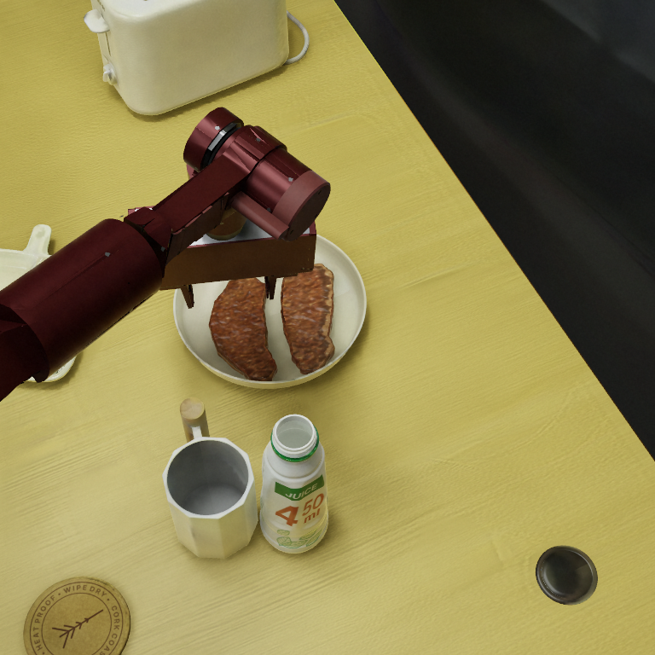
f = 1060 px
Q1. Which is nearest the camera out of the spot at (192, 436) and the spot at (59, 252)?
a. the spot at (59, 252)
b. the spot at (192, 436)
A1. a

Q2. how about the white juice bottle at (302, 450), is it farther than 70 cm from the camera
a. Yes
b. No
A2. a

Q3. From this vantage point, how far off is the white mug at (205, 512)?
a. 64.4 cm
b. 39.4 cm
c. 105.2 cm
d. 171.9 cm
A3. c

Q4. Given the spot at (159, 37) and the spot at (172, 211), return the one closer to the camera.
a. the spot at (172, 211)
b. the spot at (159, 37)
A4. a

